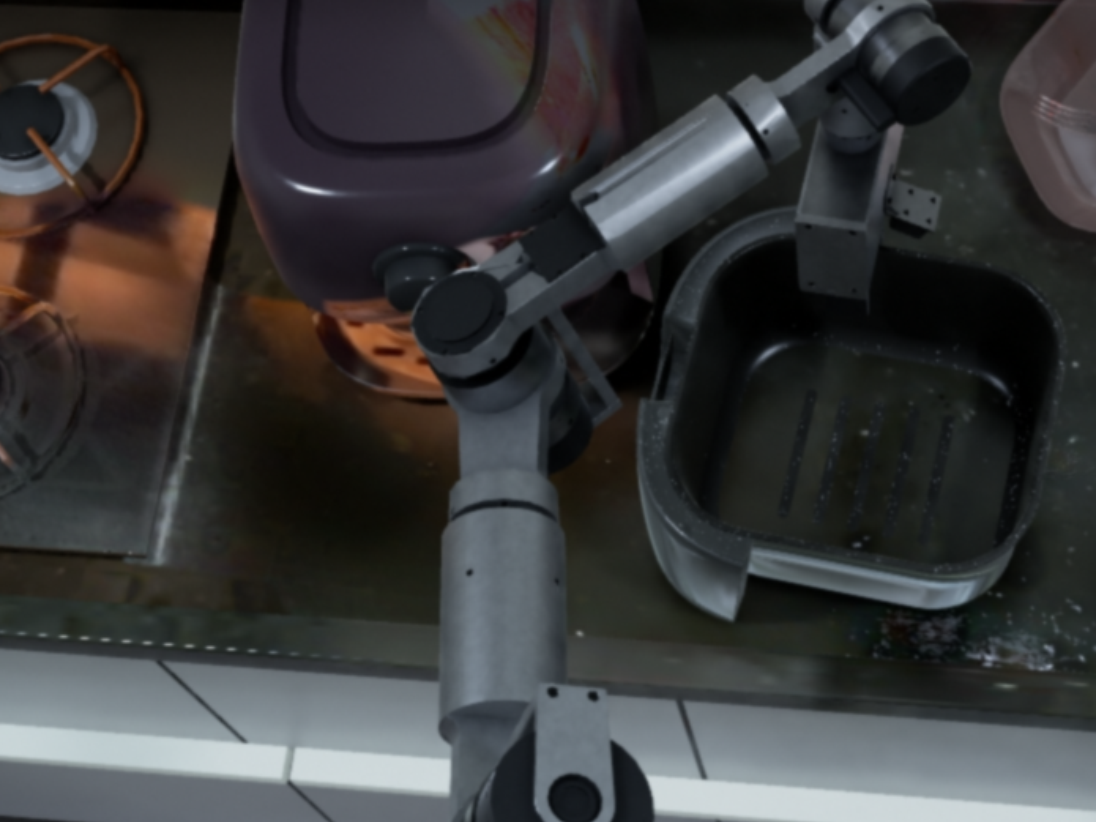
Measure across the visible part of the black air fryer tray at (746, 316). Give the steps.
True size: about 27.9 cm
Edge pixels: (654, 384), (1042, 488)
Size in pixels = sqrt((1042 - 654)^2 + (488 - 384)^2) = 402 px
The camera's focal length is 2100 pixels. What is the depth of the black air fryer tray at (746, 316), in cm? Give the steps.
Depth = focal length * true size / size in pixels = 2100 * 27.9 / 402 = 145.7 cm
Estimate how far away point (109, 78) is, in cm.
165.0
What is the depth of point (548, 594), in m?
1.09
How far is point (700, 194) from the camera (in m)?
1.13
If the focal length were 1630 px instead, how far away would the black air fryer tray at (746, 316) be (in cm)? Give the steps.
Depth = focal length * true size / size in pixels = 1630 * 27.9 / 402 = 113.1 cm
